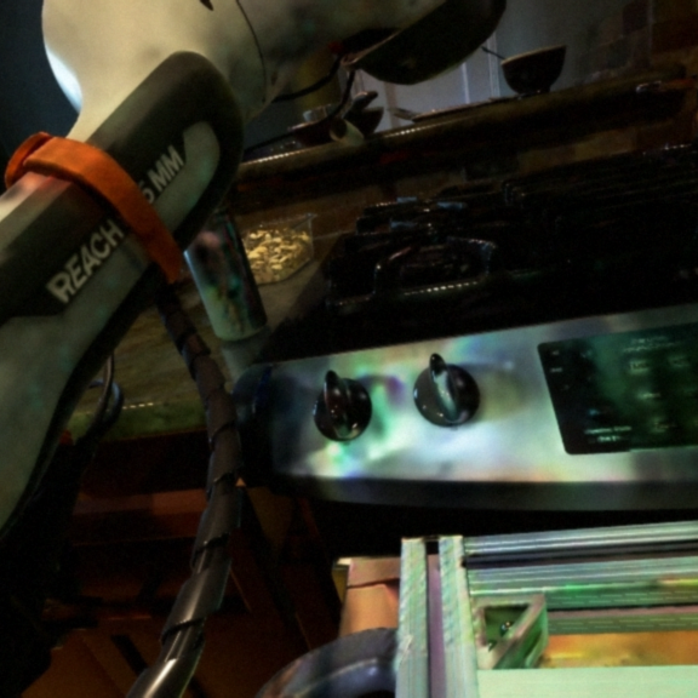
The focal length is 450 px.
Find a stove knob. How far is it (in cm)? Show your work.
Position in the image: (335, 407)
Edge pixels: (331, 441), (355, 380)
Size in the image = √((355 − 331)² + (441 − 380)²) = 66 px
True size ≈ 5.0 cm
Depth = focal length × true size / size in the image = 450 × 5.0 / 66 = 34.1 cm
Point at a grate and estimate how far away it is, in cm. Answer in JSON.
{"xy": [383, 215], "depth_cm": 67.6}
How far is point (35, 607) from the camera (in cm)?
22.1
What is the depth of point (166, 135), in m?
0.186
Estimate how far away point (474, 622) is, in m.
0.226
